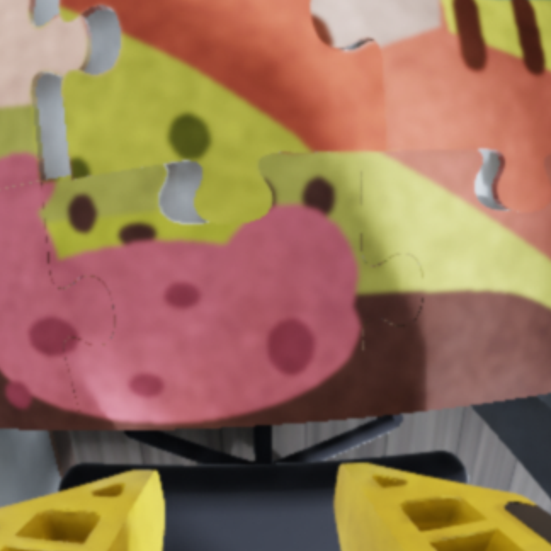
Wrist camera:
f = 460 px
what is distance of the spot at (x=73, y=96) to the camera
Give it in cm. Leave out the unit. 6.6
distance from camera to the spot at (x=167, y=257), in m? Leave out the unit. 0.072
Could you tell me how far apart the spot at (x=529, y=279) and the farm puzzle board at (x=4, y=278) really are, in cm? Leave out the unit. 9.4
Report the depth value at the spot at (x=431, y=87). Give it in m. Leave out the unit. 0.068
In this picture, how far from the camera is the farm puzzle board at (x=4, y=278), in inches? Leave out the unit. 2.8
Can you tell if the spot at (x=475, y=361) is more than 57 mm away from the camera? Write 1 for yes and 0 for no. 1
